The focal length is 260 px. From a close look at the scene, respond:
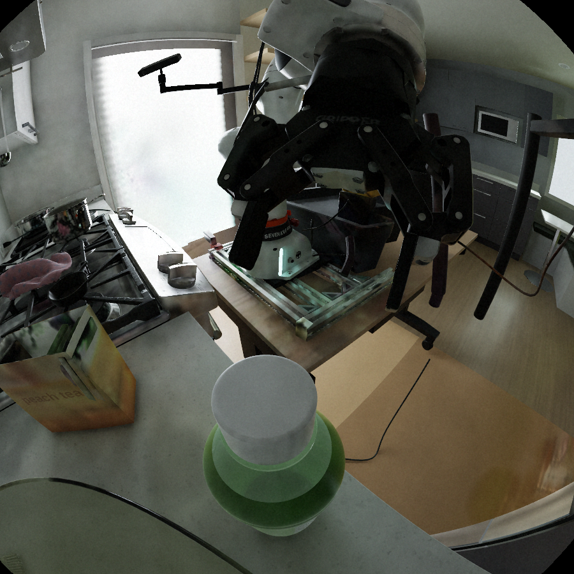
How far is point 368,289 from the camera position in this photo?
66.5 centimetres

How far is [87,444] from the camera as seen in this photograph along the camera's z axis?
21.0 centimetres

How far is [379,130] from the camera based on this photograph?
0.120 m

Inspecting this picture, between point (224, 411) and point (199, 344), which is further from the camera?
point (199, 344)

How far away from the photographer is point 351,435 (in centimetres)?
105.9

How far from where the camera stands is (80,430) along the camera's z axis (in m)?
0.222

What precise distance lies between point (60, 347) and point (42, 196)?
1.654 meters

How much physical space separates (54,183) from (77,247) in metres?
0.954

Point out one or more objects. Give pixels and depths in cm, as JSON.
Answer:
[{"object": "green bottle", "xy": [264, 506], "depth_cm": 7.0}, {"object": "orange box", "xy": [20, 381], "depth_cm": 15.1}, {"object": "pink towel", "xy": [36, 279], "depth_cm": 42.8}]

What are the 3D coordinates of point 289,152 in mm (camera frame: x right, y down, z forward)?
(2, -76, 135)

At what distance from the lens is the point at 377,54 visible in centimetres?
11.1

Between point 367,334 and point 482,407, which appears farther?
point 367,334

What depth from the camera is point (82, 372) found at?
174 mm

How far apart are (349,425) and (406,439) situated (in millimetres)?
294

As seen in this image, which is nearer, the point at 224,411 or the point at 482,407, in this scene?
the point at 224,411

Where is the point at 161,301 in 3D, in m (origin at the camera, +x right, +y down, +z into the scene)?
(-0.205, 0.023, 0.398)

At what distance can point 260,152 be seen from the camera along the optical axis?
170 mm

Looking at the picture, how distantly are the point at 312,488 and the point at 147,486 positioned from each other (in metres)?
0.227
